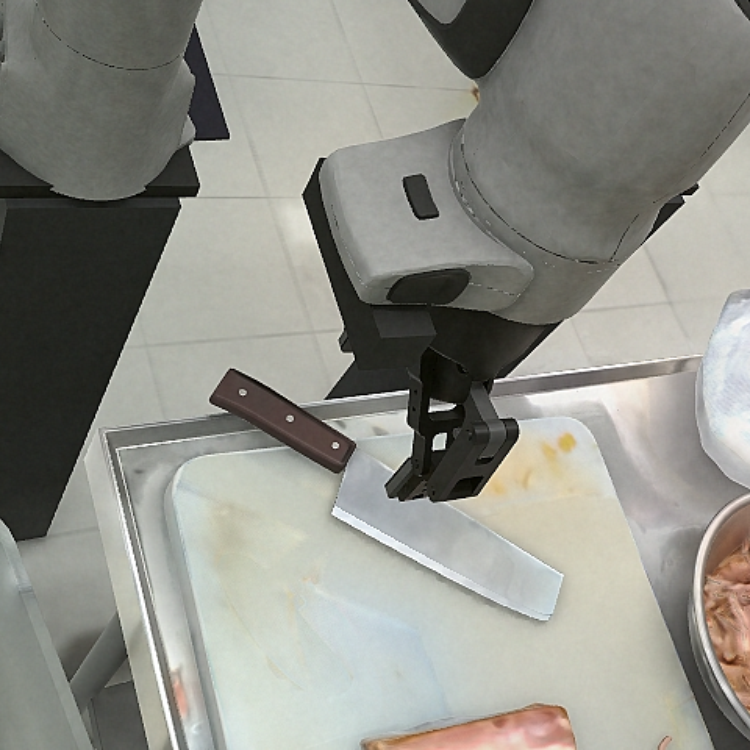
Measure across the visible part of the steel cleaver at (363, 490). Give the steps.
Physical size ≈ 32.1 cm
Opposite edges: (211, 393), (552, 611)
Size in the image = √((552 − 211)² + (611 − 393)²) = 405 px
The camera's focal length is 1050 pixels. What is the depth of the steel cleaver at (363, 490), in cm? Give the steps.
Depth = focal length × physical size / size in the image = 1050 × 32.1 / 405 = 83.2 cm
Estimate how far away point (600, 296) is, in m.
2.336
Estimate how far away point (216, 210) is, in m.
1.956
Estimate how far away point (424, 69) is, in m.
2.414
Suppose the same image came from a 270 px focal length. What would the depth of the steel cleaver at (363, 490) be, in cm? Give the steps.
Depth = focal length × physical size / size in the image = 270 × 32.1 / 405 = 21.4 cm
